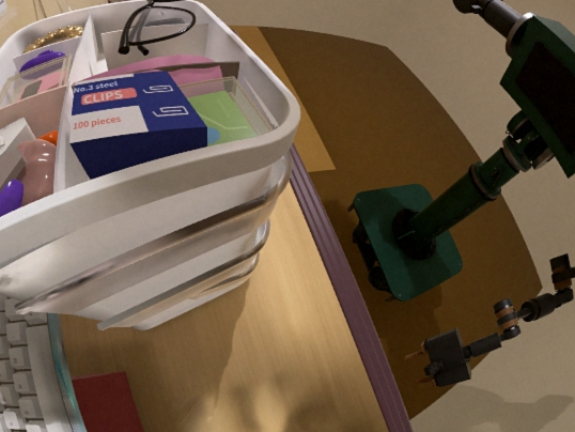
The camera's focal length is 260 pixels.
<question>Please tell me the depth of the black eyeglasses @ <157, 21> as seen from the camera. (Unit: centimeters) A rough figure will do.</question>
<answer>12 centimetres</answer>
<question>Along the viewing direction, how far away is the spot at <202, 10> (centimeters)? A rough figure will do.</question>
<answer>18 centimetres</answer>
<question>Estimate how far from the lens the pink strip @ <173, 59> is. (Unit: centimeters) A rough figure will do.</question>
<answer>12 centimetres</answer>
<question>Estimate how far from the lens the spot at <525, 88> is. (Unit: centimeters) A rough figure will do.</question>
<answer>41 centimetres</answer>
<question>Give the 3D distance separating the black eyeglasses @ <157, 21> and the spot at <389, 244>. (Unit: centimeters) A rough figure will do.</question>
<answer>105 centimetres</answer>
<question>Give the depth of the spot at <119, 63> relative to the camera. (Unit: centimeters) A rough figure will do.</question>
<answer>16 centimetres</answer>
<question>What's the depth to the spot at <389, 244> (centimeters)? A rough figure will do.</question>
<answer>101 centimetres</answer>
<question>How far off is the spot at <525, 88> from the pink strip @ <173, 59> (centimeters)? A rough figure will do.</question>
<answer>75 centimetres</answer>
